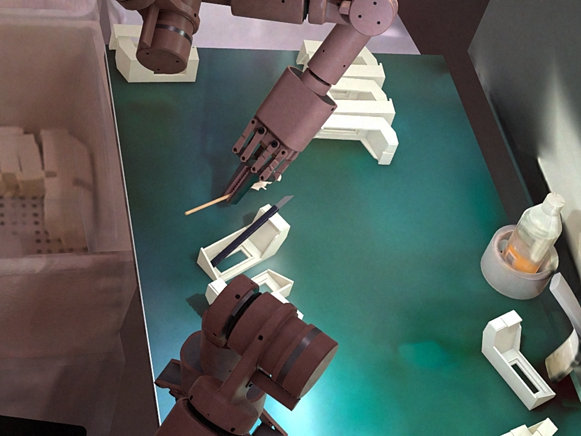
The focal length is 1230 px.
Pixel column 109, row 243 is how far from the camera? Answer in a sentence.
It's about 201 centimetres away.
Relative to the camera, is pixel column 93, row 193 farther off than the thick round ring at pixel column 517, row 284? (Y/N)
Y
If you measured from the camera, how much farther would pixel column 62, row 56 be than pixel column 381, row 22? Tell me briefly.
Just about 62 centimetres.
